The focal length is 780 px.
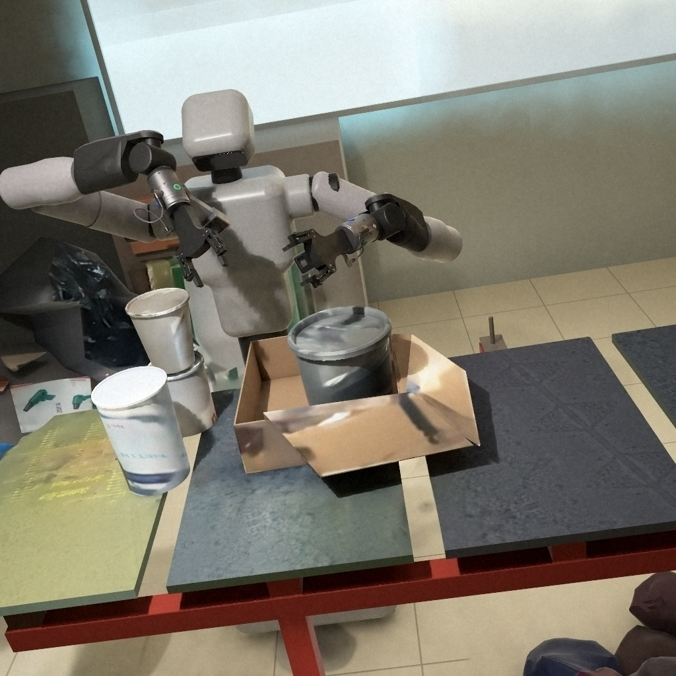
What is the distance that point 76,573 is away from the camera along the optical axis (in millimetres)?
1290

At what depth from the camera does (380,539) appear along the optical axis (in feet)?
4.080

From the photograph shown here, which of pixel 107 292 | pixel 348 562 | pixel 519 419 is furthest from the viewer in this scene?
pixel 107 292

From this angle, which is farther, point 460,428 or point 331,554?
point 460,428

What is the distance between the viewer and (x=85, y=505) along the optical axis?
4.778ft

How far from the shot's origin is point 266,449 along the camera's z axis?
4.715ft

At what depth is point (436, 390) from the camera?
1441 mm

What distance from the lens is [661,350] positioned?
160.6 centimetres

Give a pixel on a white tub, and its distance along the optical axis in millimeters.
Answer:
(154, 428), 1392 millimeters

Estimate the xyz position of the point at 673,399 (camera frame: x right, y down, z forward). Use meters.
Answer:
(0.620, 0.114, 1.449)

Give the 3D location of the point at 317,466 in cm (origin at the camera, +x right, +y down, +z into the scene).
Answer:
(-3.5, 21.7, 132.4)

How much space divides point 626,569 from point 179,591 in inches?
27.56

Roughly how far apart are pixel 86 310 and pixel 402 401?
1819mm

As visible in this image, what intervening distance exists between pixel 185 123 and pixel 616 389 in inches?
41.08

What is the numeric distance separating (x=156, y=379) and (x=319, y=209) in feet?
2.043

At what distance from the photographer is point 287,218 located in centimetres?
180.4

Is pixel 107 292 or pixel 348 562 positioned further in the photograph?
pixel 107 292

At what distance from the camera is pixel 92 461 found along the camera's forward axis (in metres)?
1.587

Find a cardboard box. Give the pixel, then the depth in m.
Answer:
(421, 397), 1.404 m
